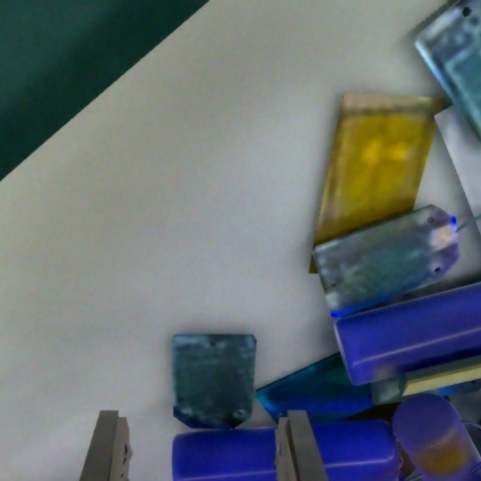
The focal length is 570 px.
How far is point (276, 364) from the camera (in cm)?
17.3
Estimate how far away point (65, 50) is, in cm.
89.2
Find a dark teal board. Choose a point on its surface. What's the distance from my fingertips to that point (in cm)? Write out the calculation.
Where the fingertips would meet: at (202, 437), depth ≈ 13.9 cm
Dark teal board: at (201, 382), depth ≈ 17.2 cm
Forward = object depth - fingertip depth = 17.2 - 13.9 = 3.3 cm
Right of the fingertips ≈ 0.0 cm
Down from the fingertips ≈ -0.5 cm
Distance = sqrt(forward^2 + right^2 + down^2) = sqrt(3.3^2 + 0.0^2 + (-0.5)^2) = 3.3 cm
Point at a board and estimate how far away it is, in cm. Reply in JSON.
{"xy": [364, 265], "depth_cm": 14.8}
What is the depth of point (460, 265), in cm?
15.6
